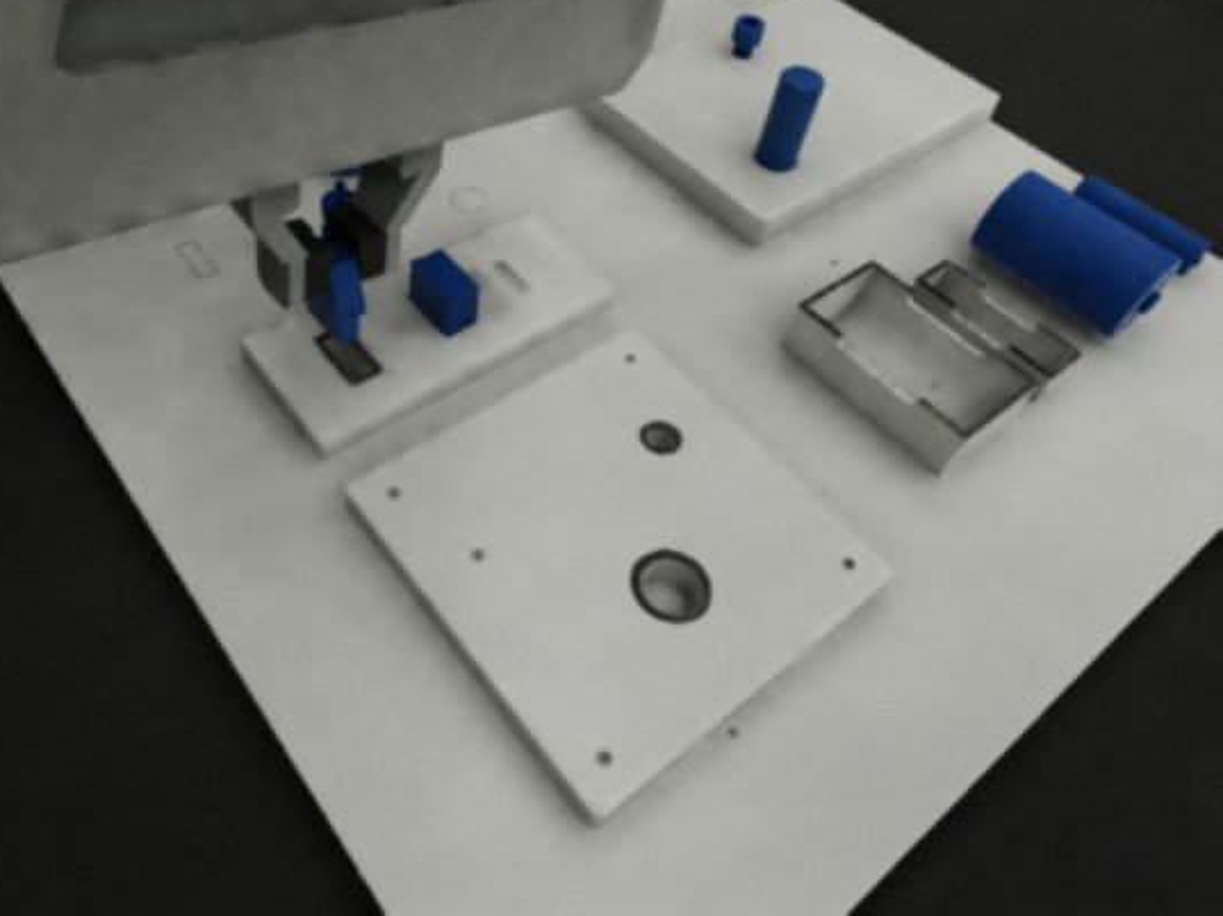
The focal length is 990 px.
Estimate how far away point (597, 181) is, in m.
0.389
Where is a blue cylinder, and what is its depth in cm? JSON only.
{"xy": [777, 156], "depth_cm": 37.4}
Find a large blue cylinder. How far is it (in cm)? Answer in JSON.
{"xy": [1076, 240], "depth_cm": 34.0}
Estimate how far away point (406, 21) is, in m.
0.231
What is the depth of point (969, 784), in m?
0.245
